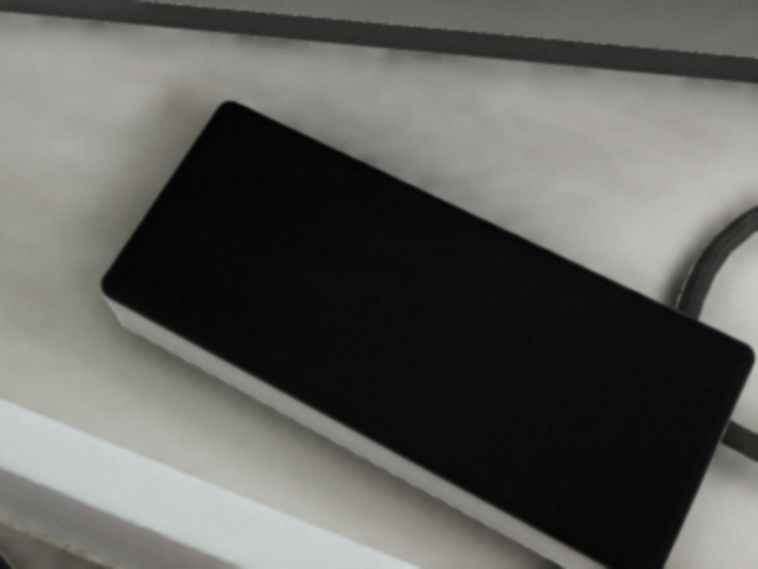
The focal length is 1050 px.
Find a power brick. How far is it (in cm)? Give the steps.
Location: (548, 388)
Endpoints: (144, 213), (704, 478)
Span in pixels = √((704 - 144)² + (478 - 213)²) = 620 px
Physical span ≈ 14.8 cm
Distance from the camera = focal length × physical span / span in pixels = 1050 × 14.8 / 620 = 25.1 cm
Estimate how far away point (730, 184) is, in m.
0.295
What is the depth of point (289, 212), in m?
0.266
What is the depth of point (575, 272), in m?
0.255
